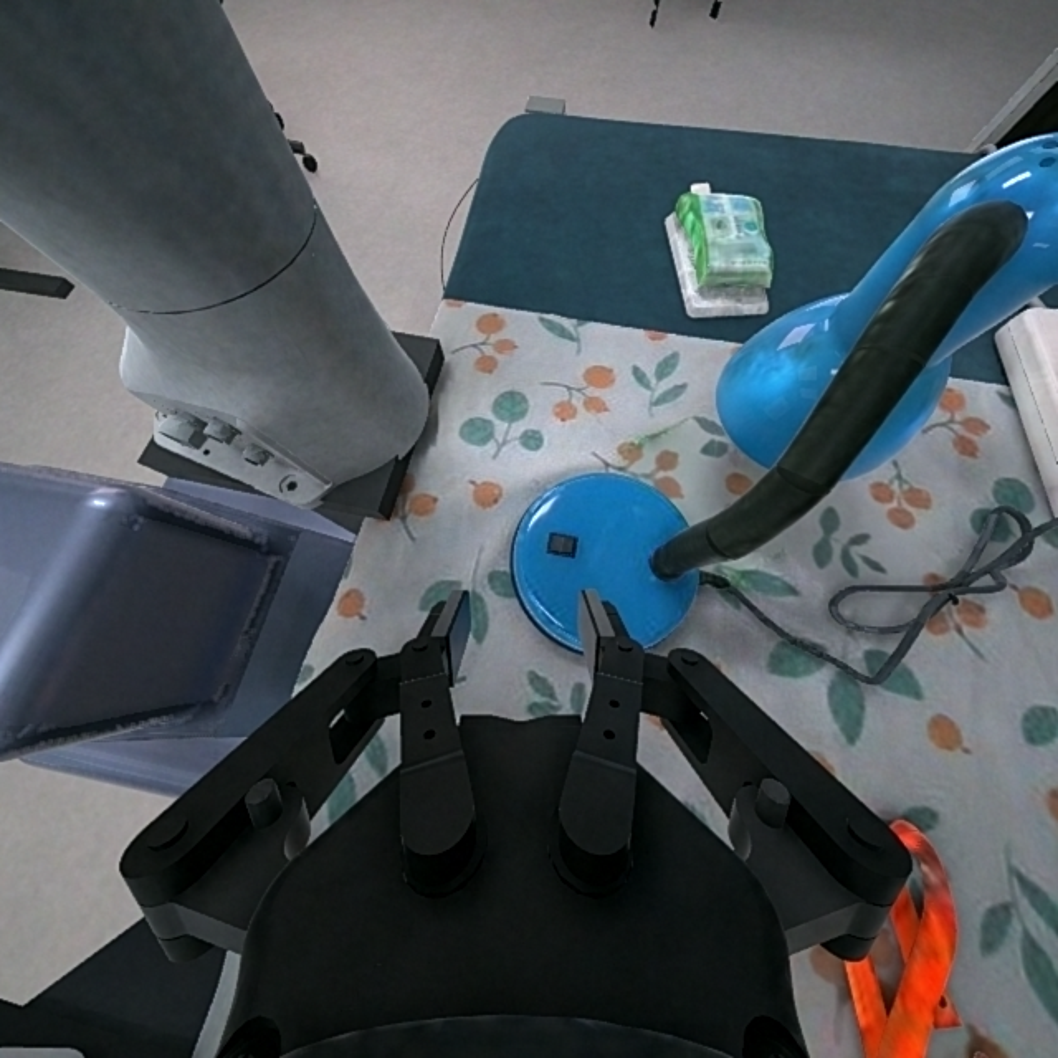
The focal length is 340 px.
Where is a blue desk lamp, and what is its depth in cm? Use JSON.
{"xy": [640, 549], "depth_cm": 25.2}
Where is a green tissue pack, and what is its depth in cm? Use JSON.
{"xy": [733, 222], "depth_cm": 34.8}
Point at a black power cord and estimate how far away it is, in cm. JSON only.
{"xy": [1015, 554], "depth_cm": 25.5}
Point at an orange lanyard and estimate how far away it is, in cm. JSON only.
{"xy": [878, 1034], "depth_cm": 19.4}
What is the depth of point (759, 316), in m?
0.355
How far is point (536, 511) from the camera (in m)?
0.262
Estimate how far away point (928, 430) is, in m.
0.315
